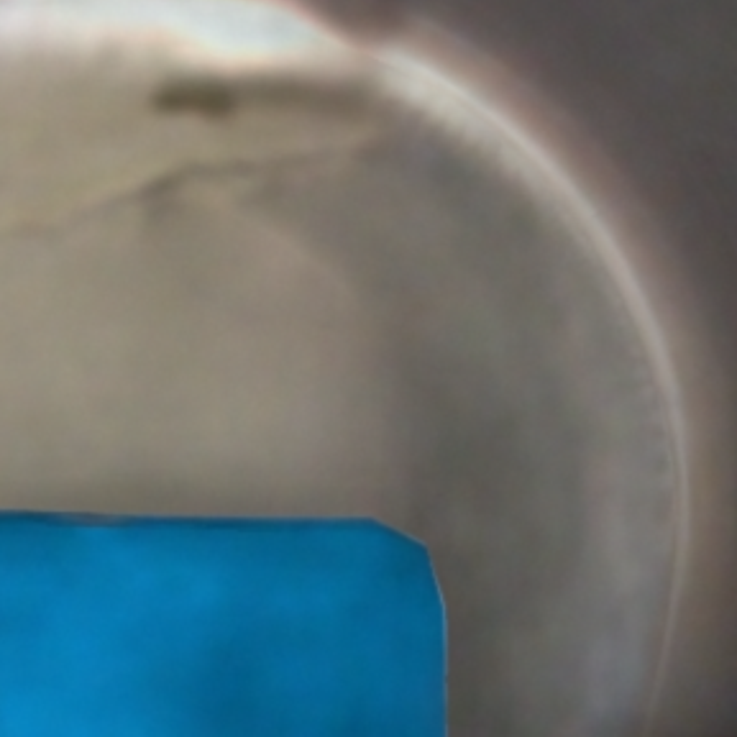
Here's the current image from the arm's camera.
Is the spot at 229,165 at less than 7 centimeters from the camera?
no
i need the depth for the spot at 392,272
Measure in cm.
Roughly 10.3 centimeters.
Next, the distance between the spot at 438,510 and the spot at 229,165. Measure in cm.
Roughly 6.7 centimeters in a straight line.
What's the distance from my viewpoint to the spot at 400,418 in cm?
9.7 centimeters.
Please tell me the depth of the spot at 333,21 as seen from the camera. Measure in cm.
It's about 9.6 centimeters away.
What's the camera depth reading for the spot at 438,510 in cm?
That's 9.5 centimeters.
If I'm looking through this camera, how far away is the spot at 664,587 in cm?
Looks like 8.8 centimeters.
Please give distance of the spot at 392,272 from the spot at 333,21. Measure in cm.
About 4.5 centimeters apart.
